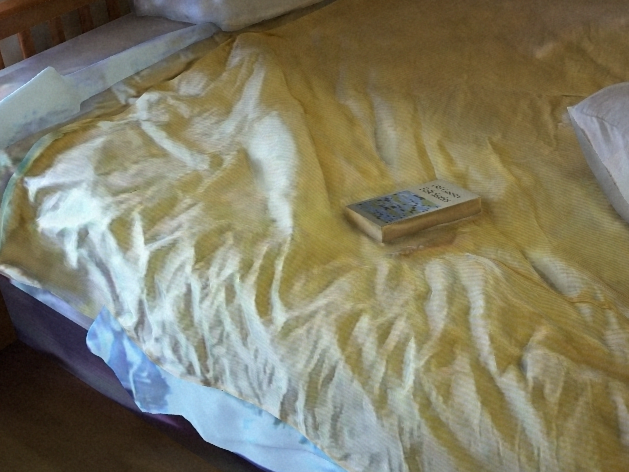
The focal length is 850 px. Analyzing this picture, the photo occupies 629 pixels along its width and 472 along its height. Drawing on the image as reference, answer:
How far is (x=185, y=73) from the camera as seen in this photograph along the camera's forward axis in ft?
6.20

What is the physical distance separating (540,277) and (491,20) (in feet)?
3.25

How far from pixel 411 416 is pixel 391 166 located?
1.881ft

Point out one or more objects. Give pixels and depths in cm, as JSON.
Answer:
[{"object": "paperback book", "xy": [432, 209], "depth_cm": 139.9}]

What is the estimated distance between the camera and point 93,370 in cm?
211.8

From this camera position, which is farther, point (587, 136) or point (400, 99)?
point (400, 99)

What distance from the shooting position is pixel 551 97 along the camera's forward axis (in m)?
1.76

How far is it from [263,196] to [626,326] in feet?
2.15

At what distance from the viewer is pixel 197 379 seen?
54.16 inches

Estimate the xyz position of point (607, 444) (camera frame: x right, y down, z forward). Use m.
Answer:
(0.347, 0.247, 1.005)

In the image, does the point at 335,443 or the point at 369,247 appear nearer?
the point at 335,443

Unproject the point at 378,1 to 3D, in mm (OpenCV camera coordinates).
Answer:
(171, -628, 2270)

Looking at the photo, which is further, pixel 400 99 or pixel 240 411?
pixel 400 99

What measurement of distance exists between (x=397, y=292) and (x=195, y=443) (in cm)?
90.8

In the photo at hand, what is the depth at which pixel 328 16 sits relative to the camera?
86.75 inches

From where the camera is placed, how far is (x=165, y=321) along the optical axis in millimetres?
1377

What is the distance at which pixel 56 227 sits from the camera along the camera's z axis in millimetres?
1530

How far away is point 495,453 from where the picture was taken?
3.498 ft
